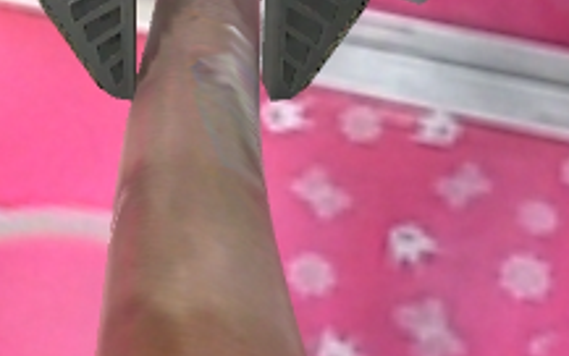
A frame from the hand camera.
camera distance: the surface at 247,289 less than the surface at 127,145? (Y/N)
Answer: Y
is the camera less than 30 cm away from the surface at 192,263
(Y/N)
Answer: Y
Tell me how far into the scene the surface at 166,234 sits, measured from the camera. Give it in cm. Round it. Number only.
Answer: 22
